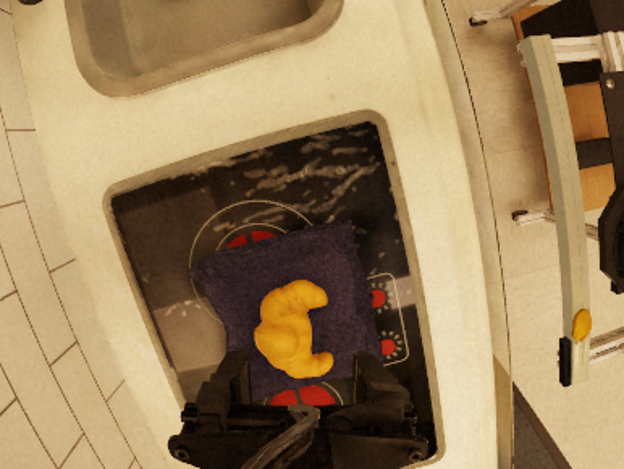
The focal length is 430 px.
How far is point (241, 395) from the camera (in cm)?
19.1
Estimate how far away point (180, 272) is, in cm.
27.8
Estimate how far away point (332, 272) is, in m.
0.262
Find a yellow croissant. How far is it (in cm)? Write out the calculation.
Pixel: (286, 346)
Endpoints: (288, 284), (296, 378)
Apparent span = sqrt((296 - 288)**2 + (378 - 284)**2) = 94 px
True span ~ 5.9 cm
Distance = focal length * true span / apparent span = 430 * 5.9 / 94 = 27.0 cm
